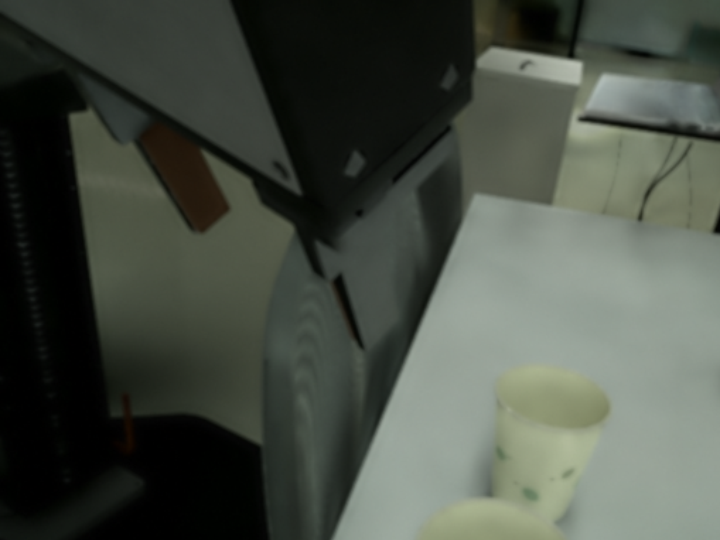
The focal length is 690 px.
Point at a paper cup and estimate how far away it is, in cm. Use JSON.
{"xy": [548, 424], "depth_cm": 47.2}
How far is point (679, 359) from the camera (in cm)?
66.7
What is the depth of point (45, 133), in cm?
75.3
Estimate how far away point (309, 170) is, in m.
0.112
